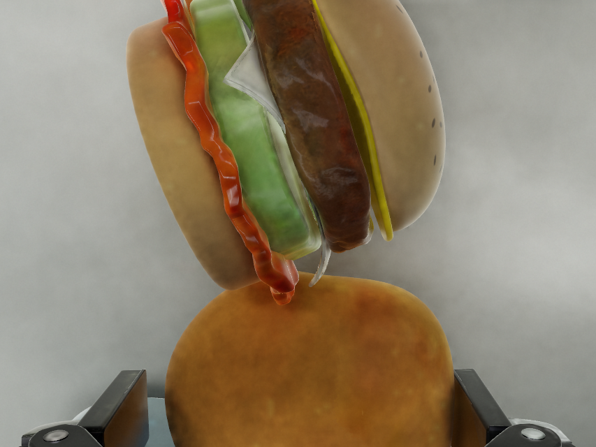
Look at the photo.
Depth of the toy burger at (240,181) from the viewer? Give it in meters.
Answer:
About 0.118 m
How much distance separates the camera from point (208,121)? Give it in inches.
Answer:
About 4.5 in
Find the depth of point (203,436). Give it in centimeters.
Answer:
About 15.1 cm
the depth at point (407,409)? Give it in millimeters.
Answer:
About 147 mm
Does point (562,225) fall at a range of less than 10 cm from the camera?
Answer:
No
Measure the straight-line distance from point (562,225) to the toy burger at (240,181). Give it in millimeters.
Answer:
About 118 mm
